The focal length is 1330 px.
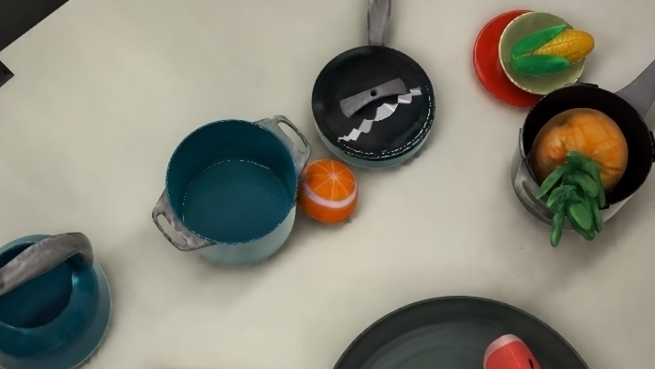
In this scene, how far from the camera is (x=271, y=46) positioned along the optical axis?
126.8 centimetres

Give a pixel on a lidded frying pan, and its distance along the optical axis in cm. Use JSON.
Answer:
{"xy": [391, 95], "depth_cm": 121.0}

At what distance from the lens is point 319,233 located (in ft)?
3.964

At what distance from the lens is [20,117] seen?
123.6 centimetres

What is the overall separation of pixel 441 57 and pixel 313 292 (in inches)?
10.28

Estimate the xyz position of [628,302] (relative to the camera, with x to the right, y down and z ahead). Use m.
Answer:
(0.269, 0.105, 1.196)

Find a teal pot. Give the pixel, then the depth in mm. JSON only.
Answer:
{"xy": [236, 200], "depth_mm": 1214}

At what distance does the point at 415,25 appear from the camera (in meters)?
1.280

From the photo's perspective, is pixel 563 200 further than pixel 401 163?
No

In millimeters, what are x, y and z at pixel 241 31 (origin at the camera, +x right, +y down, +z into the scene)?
(-83, -146, 1272)

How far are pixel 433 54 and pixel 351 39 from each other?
0.258 feet

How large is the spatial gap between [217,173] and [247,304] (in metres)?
0.126

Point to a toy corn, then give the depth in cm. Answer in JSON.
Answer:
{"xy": [524, 56], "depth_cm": 121.6}

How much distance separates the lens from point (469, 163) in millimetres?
1235

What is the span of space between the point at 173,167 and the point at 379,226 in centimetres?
19.8

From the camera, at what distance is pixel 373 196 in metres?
1.222

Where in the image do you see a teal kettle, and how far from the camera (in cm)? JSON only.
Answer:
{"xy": [62, 306], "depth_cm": 117.7}

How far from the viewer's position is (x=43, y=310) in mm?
1175

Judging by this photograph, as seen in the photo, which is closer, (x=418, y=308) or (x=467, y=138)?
(x=418, y=308)

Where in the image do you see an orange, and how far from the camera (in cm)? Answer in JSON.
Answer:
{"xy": [320, 184], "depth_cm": 117.4}

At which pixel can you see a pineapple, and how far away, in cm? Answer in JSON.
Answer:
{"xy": [578, 179], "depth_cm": 111.1}

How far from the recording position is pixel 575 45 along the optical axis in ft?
3.971
